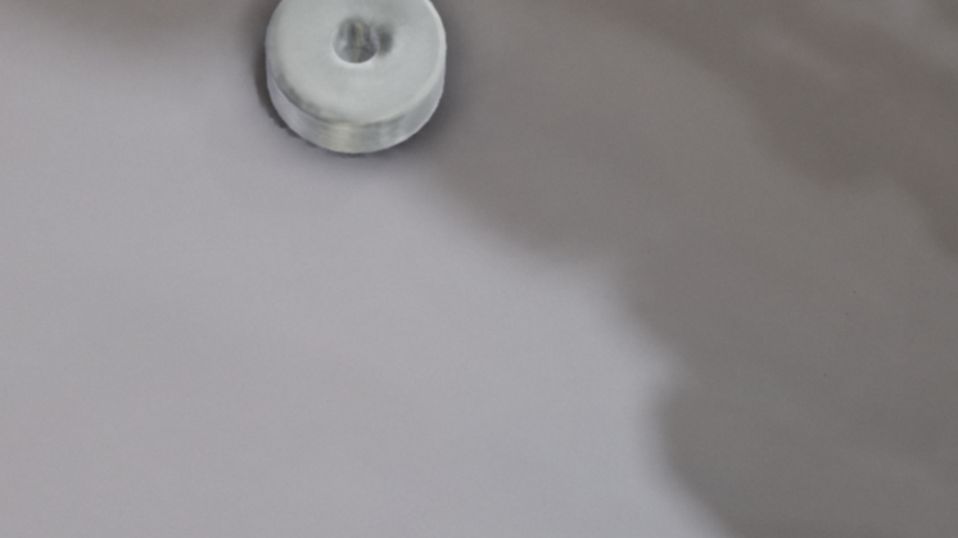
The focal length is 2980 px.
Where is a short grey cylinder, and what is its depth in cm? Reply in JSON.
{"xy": [373, 53], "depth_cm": 41.1}
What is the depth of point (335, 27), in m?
0.41
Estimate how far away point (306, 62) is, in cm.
40.3
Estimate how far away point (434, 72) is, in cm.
40.3
